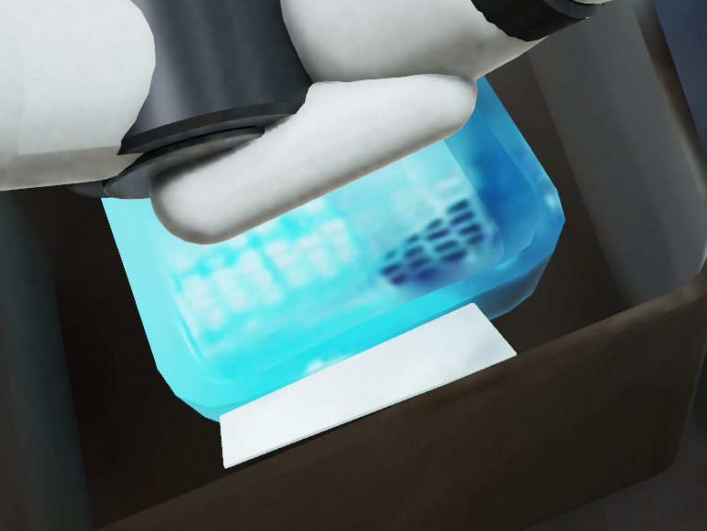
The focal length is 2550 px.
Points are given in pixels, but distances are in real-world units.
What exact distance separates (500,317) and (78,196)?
11.43 inches

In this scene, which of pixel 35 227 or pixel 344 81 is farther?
pixel 35 227

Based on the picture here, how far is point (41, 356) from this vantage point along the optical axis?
157.6cm

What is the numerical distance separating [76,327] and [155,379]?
67mm

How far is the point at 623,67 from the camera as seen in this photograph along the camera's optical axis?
4.923ft

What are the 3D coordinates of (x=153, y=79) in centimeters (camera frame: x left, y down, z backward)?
(6.1, -5.7, -78.2)

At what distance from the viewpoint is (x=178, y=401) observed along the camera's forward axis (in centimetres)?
163.6

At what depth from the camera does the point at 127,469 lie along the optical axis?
5.305 feet

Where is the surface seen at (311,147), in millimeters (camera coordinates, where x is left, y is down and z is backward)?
(13, -37, -798)

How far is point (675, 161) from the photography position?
142.3cm

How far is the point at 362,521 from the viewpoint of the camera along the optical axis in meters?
1.439

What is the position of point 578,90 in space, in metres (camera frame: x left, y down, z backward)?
(-0.144, -0.112, -1.628)

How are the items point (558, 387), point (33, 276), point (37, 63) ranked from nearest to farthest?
point (37, 63), point (558, 387), point (33, 276)

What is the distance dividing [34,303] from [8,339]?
107 millimetres

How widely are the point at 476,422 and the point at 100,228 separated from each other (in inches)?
16.61

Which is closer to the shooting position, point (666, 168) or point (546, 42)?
point (666, 168)

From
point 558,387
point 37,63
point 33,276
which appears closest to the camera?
point 37,63

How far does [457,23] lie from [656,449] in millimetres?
808

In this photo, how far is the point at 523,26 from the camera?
0.774 metres

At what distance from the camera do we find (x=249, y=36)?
792 millimetres

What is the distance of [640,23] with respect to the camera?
1441 mm

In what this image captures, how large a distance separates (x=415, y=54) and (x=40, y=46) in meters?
0.116

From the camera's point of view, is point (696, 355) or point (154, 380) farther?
point (154, 380)
